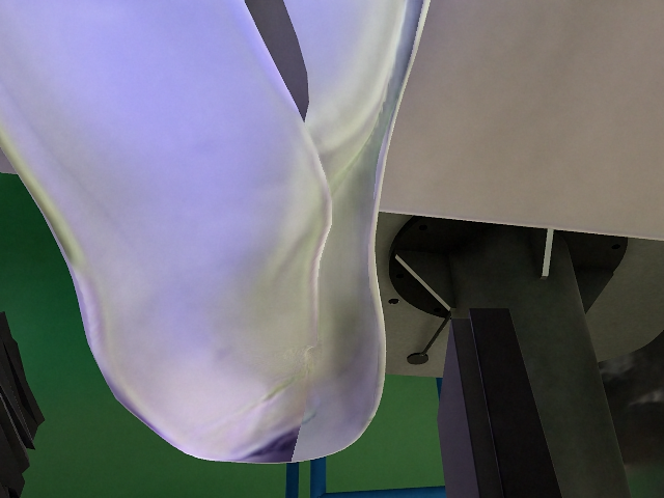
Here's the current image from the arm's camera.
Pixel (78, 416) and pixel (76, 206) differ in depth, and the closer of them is pixel (76, 206).
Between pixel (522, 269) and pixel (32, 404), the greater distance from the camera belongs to pixel (522, 269).
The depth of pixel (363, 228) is 186 millimeters.
